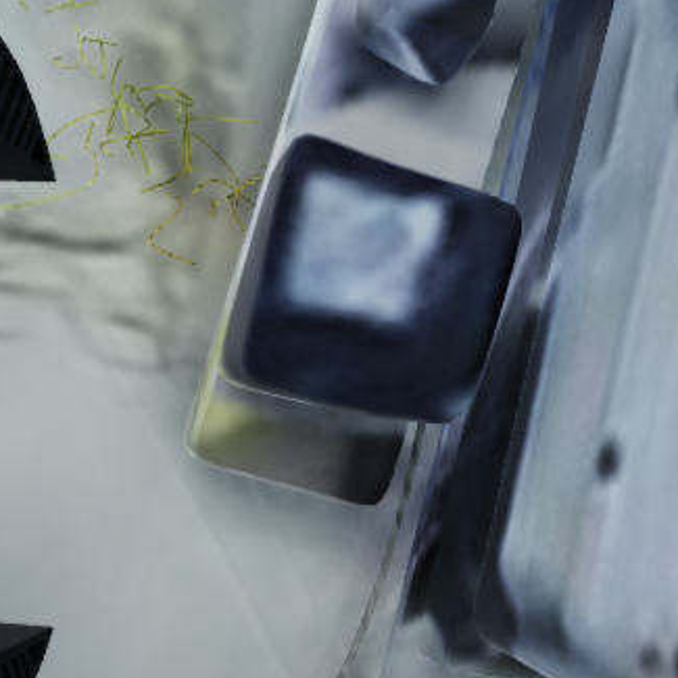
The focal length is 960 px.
Which is farther from the spot the photo was taken from, the spot at pixel [265, 372] or the spot at pixel [482, 418]?
a. the spot at pixel [265, 372] b. the spot at pixel [482, 418]

b

how far is the spot at pixel [374, 370] from the dark rounded cube located at [366, 247] in real life
a. 114 millimetres b. 57 millimetres c. 28 millimetres d. 229 millimetres

c

Could you figure out which of the spot at pixel [610, 159] and the spot at pixel [374, 370] is farther away?
a. the spot at pixel [374, 370] b. the spot at pixel [610, 159]

b

Give me the direct distance from the spot at pixel [389, 80] to the spot at pixel [343, 88].

14 millimetres.

What's the distance to the spot at pixel [474, 409] from the camera position?
a. 310 millimetres b. 220 millimetres

a

Give me the range from the camera to the dark rounded cube located at [366, 247].
a. 227 millimetres b. 142 millimetres

a

i need the depth for the spot at pixel [343, 88]
a. 555 millimetres b. 140 millimetres c. 70 millimetres d. 279 millimetres

d

distance camera the spot at pixel [389, 80]
a. 541 millimetres b. 282 millimetres

b

